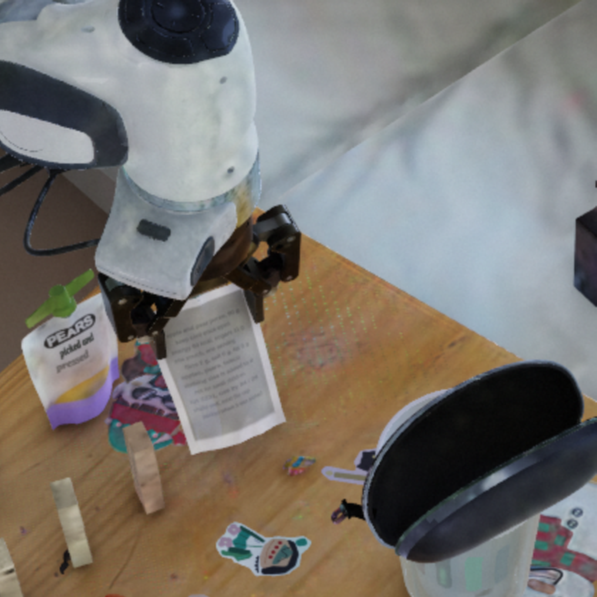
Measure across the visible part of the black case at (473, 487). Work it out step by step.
Physical span ≈ 9.3 cm
Edges: (428, 402), (499, 534)
Span in pixels = √((499 − 428)² + (534 − 402)²) = 150 px
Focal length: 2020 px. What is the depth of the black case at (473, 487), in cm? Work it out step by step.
Distance = focal length × physical span / span in pixels = 2020 × 9.3 / 150 = 125.2 cm
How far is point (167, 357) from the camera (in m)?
1.465
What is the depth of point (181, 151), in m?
1.216
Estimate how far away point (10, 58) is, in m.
1.210
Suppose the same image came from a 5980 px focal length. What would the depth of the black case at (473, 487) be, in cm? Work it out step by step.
Distance = focal length × physical span / span in pixels = 5980 × 9.3 / 150 = 370.8 cm
